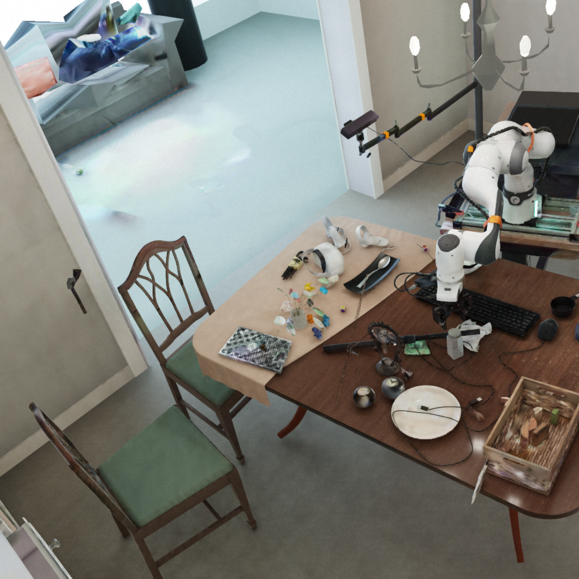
Depth-wise, of the black cup seen at [564, 308] and the point at [274, 533], the nearer is the black cup seen at [564, 308].
The point at [152, 345] is farther from the camera than the artificial flowers seen at [299, 314] by 42 centimetres.
The point at [396, 469] lies at roughly 300 centimetres from the camera.
The chair seen at [181, 467] sits 268 centimetres from the camera.
The point at [297, 570] lies at roughly 274 centimetres from the camera.
In the depth comparison of the point at [301, 534] and the point at [478, 443], the closer one is the point at [478, 443].
